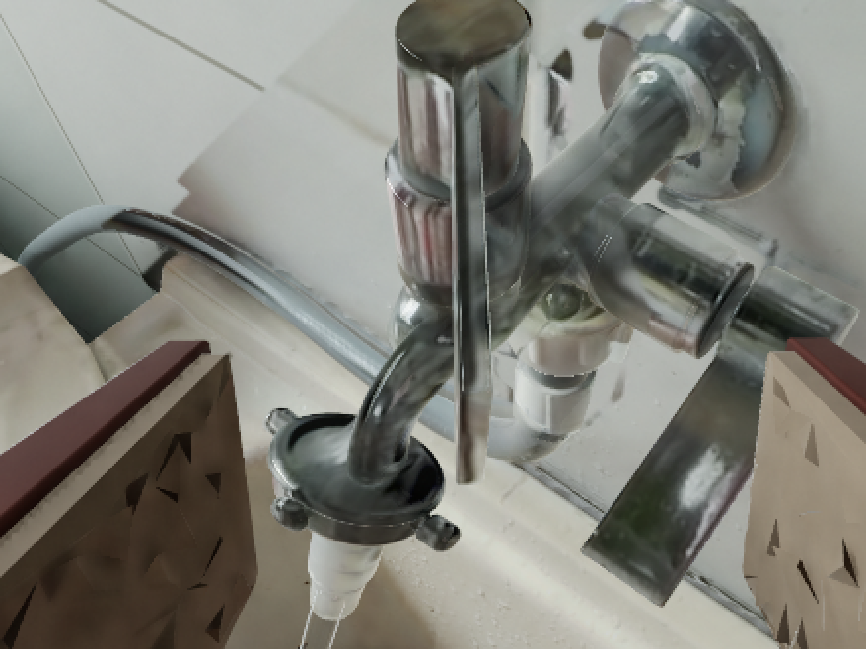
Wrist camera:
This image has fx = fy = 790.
What about the chrome tap at pixel column 667, row 105, within 60 millimetres of the jaw tips?
A. No B. Yes
Answer: A
tcp to the flat chrome handle at pixel column 681, row 480 along the approach axis, how far
A. 62 millimetres B. 112 millimetres
Answer: A
What distance is the spot at pixel column 649, row 34 from the camera at?
A. 109 millimetres B. 171 millimetres
Answer: B
Before approaching the flat chrome handle at pixel column 681, row 480, how far must I move horizontally and vertically to be lined up?
A. left by 32 millimetres, up by 34 millimetres B. left by 32 millimetres, down by 34 millimetres C. right by 32 millimetres, down by 34 millimetres D. right by 32 millimetres, up by 34 millimetres
Answer: C
Right or left: which way to slide the gripper toward the spot at pixel column 649, row 34?
A. left B. right
Answer: B
How big a vertical shift, in the end effector's frame, aims the gripper at the spot at pixel column 649, row 34?
A. down by 42 millimetres B. up by 42 millimetres
Answer: B
